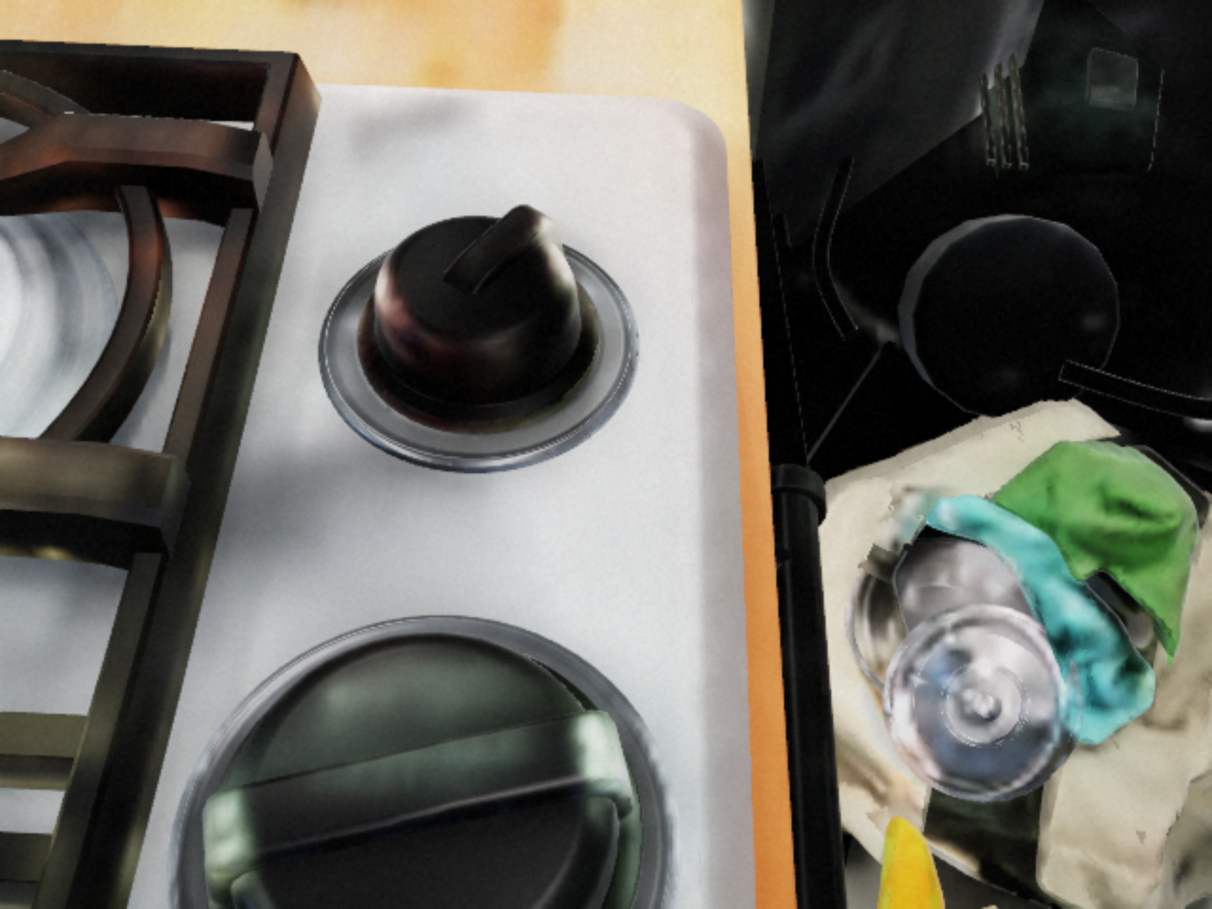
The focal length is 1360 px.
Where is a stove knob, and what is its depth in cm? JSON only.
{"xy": [480, 285], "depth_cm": 20.2}
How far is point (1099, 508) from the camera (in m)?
0.676
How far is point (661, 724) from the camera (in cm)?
17.9
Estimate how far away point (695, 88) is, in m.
0.277
